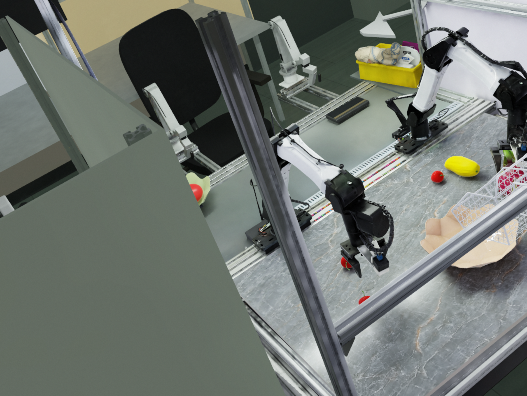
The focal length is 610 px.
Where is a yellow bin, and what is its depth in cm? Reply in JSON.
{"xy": [383, 73], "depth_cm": 254.6}
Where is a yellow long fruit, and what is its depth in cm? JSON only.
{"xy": [470, 167], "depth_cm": 188.4}
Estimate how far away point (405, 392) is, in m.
1.388
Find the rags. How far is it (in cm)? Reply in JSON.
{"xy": [362, 55], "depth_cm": 256.3}
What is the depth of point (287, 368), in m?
1.593
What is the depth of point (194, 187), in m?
2.212
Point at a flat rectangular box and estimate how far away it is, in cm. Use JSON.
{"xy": [351, 109], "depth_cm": 244.7}
